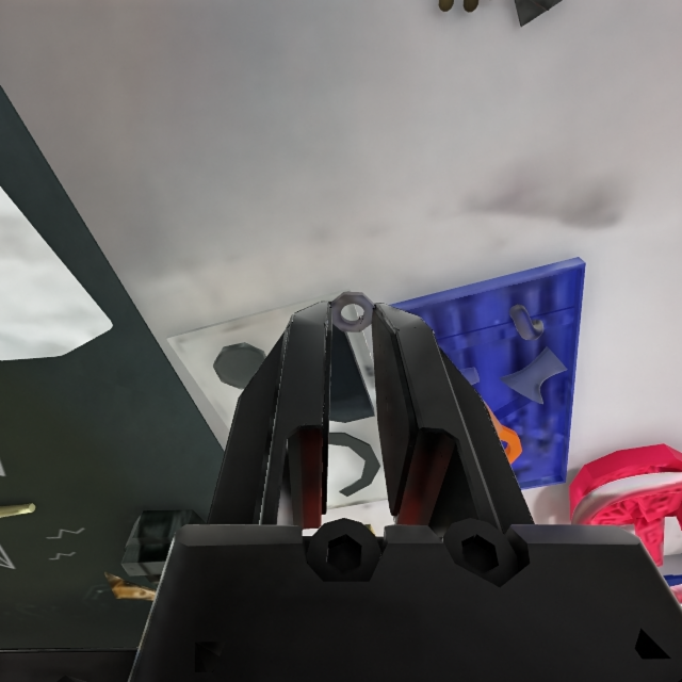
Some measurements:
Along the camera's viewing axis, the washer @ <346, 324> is 0.108m out.
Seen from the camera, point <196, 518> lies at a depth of 0.226m.
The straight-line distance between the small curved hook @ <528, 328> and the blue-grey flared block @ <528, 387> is 0.025m.
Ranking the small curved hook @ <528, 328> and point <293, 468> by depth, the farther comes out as the small curved hook @ <528, 328>.
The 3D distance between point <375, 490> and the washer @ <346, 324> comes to 0.137m.
